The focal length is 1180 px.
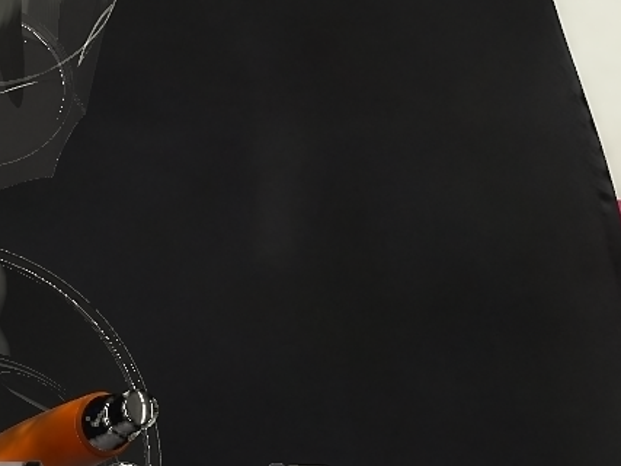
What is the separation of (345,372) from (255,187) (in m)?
0.060

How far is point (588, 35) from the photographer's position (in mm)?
396

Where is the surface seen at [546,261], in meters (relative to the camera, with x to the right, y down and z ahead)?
(0.068, 0.008, 0.353)

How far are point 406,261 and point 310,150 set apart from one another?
4.3cm

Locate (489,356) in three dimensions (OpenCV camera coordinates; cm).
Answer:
(4.9, 3.4, 33.6)

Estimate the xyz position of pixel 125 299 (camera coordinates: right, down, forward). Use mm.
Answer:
(-50, 18, 316)

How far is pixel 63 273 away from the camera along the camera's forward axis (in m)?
0.316

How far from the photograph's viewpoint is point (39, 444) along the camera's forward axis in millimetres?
183

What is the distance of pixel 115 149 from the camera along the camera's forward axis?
1.105ft

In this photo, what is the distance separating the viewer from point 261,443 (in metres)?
0.307

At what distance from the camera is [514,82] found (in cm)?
37.9

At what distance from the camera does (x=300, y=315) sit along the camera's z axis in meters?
0.328

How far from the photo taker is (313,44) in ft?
1.208

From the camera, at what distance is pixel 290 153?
35.0 cm
